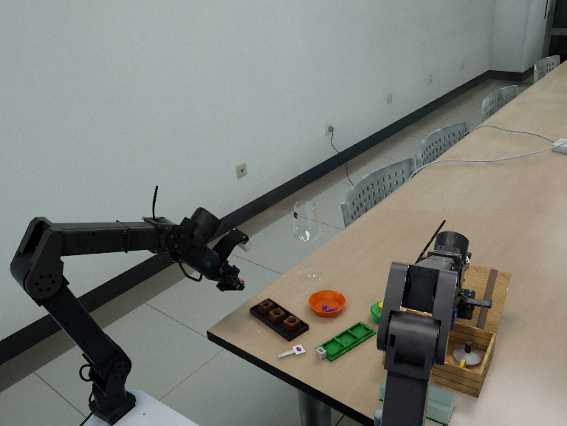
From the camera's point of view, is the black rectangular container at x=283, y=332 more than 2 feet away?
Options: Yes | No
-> Yes
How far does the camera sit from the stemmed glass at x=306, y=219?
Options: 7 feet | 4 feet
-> 4 feet
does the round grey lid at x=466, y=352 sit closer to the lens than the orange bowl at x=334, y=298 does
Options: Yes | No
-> Yes
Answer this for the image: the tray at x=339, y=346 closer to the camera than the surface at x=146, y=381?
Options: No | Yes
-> Yes
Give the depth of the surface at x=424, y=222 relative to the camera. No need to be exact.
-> 5 feet
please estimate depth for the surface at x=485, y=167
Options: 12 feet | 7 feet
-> 7 feet
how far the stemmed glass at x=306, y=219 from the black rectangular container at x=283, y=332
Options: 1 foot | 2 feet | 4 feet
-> 1 foot
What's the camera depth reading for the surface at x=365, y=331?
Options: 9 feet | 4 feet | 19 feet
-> 4 feet
